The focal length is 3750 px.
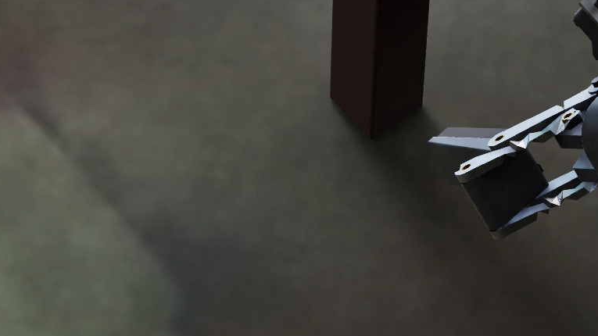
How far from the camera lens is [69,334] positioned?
2.622m

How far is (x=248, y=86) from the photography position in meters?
2.739

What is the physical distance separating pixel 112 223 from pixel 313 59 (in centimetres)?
20.2

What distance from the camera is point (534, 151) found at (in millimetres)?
2710

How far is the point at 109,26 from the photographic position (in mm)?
2768

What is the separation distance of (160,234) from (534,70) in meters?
0.306

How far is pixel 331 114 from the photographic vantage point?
107.33 inches

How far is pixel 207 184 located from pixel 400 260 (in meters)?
0.152

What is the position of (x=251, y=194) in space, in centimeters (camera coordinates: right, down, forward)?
(-3.4, 1.9, 268.7)

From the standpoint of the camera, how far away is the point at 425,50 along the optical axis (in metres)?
2.668

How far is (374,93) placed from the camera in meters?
2.663

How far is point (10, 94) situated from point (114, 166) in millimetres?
99

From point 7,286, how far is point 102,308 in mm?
69

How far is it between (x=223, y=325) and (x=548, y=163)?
27.0 centimetres

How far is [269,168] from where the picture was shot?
106.30 inches

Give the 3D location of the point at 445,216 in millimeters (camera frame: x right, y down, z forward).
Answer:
(105, 35, 2679)

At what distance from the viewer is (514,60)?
2754 millimetres

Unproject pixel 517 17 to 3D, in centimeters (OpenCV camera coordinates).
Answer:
(16.2, -11.1, 277.6)
